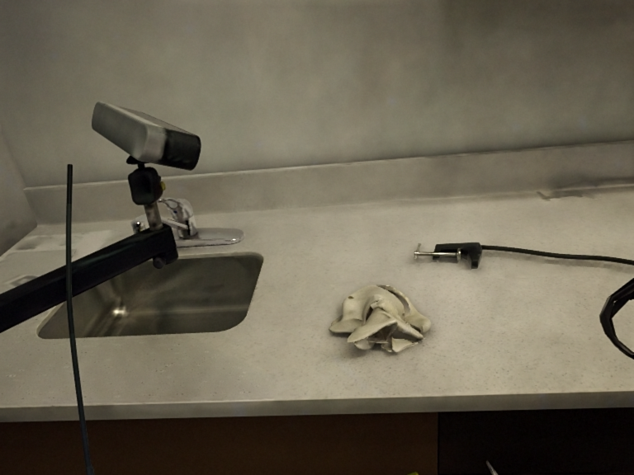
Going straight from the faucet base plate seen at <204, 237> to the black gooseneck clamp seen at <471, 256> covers 560 mm.
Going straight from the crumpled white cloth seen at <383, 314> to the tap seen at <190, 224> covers 539 mm.
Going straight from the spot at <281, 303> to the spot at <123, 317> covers 471 mm.
